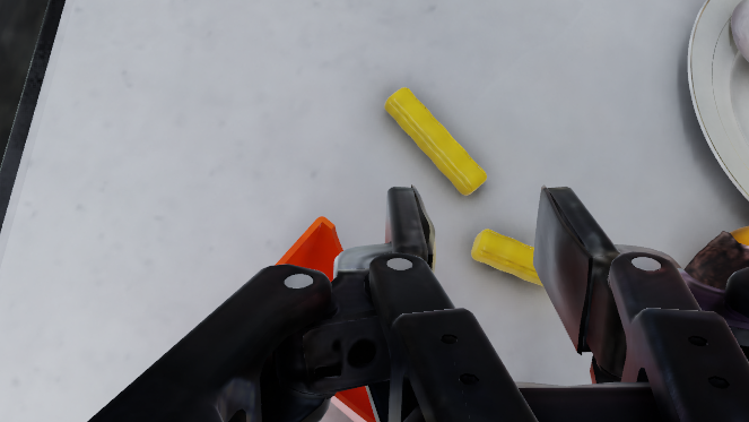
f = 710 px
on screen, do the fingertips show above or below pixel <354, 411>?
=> In the photo, the fingertips are above pixel <354, 411>.
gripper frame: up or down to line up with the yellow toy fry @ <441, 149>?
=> It's down in the gripper's frame.
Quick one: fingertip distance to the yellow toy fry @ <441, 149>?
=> roughly 4.9 in
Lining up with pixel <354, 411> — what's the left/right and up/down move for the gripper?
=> It needs 1.1 in left and 2.7 in down.
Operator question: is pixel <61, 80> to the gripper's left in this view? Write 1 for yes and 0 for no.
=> 1
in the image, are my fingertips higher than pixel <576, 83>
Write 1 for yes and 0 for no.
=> 0.
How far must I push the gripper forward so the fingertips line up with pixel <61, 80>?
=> About 4.9 in, forward only.
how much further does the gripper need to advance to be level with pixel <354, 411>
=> 0.6 in or so.
